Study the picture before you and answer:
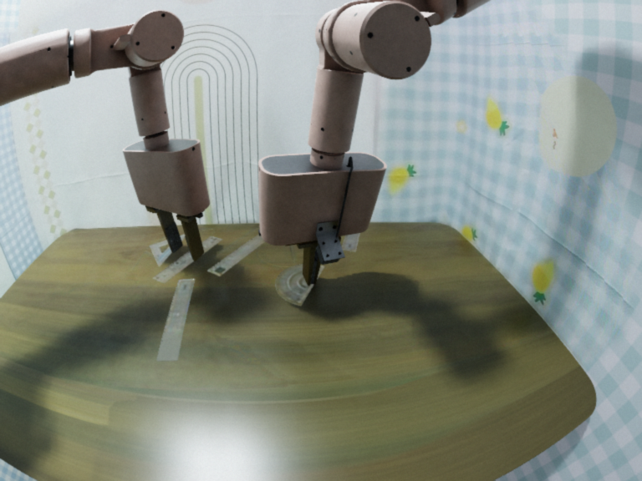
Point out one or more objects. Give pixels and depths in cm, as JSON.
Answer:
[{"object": "clear half circle protractor", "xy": [298, 291], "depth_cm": 40.7}, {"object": "clear triangle ruler", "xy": [157, 252], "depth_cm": 46.6}, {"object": "clear straight ruler", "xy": [243, 253], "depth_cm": 48.6}]

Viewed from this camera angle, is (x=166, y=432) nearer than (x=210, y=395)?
Yes

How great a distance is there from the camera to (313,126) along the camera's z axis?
0.270 metres

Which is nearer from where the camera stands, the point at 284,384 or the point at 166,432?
the point at 166,432

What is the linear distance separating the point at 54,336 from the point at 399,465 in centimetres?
46.5

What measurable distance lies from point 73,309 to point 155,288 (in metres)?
0.153

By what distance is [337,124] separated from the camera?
25.8cm

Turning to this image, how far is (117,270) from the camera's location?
41.2cm

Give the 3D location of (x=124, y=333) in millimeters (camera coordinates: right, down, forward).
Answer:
(-262, 124, 298)

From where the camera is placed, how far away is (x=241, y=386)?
26.5cm

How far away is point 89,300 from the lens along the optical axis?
0.336 m

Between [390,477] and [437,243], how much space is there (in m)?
0.473

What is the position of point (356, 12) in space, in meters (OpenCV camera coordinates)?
(0.025, -0.160, 0.151)

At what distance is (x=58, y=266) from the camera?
0.392m

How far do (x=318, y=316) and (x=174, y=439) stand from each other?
0.776 ft

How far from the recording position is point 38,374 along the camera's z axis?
7.91 inches

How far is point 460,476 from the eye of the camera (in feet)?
0.574
